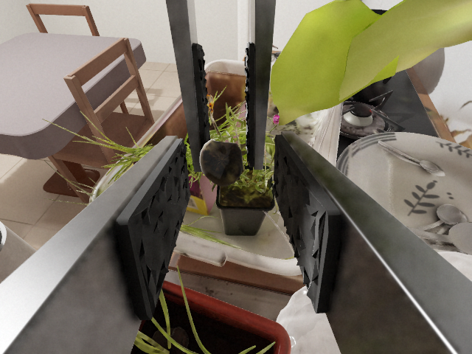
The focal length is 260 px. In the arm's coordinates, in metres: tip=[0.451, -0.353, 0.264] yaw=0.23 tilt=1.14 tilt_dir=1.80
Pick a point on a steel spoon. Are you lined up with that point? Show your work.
Steel spoon: at (450, 214)
Spot straight below the gripper: (237, 313)
Gap right in the picture ~ 0.290 m
Gap up in the picture ~ 0.122 m
Picture right, in the arm's axes = (cos(yaw), sin(yaw)) = (cos(0.23), sin(0.23)) = (0.974, 0.228)
Picture up, in the arm's axes = (-sin(yaw), cos(yaw)) = (-0.228, 0.974)
Move = gap right * picture right + gap up * picture up = 0.290 * (0.974, 0.228) + 0.122 * (-0.228, 0.974) = (0.255, 0.185) m
Target = tip + move = (0.451, -0.353) + (0.255, 0.185) = (0.706, -0.168) m
Distance to move = sqrt(0.255**2 + 0.185**2) = 0.315 m
Lined up (within 0.02 m)? 0.315 >= 0.02, so no
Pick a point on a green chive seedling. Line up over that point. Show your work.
Green chive seedling: at (198, 340)
Spot straight below the gripper: (237, 313)
Gap right in the picture ~ -0.028 m
Gap up in the picture ~ -0.026 m
Picture right, in the arm's axes = (cos(yaw), sin(yaw)) = (cos(0.23), sin(0.23)) = (0.974, 0.228)
Picture up, in the arm's axes = (-sin(yaw), cos(yaw)) = (-0.228, 0.974)
Move = gap right * picture right + gap up * picture up = -0.028 * (0.974, 0.228) + (-0.026) * (-0.228, 0.974) = (-0.021, -0.032) m
Target = tip + move = (0.451, -0.353) + (-0.021, -0.032) = (0.430, -0.385) m
Distance to move = sqrt((-0.021)**2 + (-0.032)**2) = 0.038 m
Lined up already (within 0.02 m)? 0.038 >= 0.02, so no
